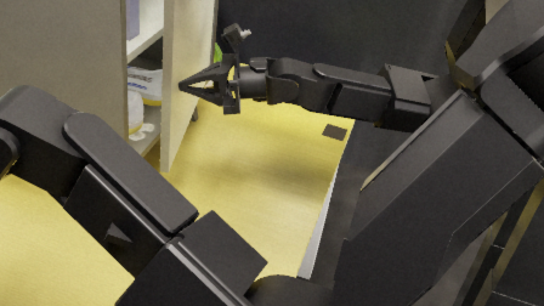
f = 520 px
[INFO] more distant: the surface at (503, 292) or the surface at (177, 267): The surface at (503, 292)
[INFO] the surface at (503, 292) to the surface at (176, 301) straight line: 48.4 cm
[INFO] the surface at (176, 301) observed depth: 45.2 cm
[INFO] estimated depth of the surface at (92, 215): 50.6 cm
